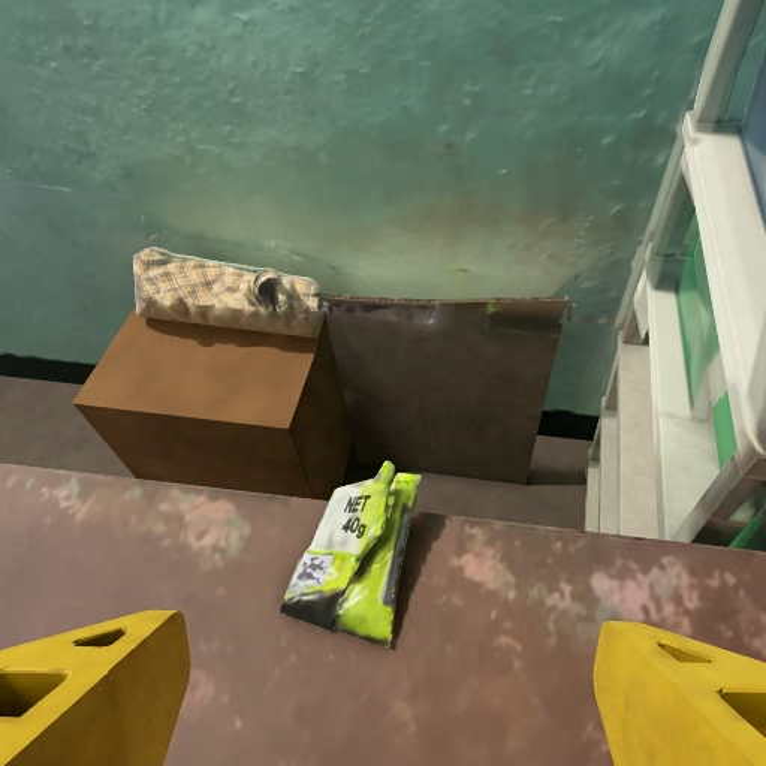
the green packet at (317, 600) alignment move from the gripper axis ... left 0.042 metres; down 0.151 metres
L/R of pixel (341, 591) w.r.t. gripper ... left
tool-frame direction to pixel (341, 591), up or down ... down
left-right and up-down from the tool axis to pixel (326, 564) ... left 0.038 metres; down 0.135 metres
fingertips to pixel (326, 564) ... 0.234 metres
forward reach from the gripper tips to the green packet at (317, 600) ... 0.176 metres
